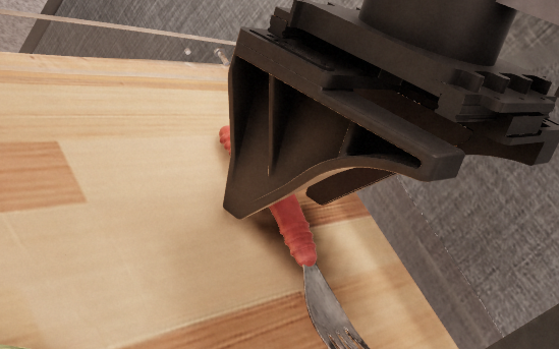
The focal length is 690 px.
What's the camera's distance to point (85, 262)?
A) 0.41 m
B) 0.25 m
B
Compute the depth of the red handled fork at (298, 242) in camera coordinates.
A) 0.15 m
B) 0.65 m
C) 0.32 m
C
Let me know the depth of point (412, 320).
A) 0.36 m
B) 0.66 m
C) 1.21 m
A
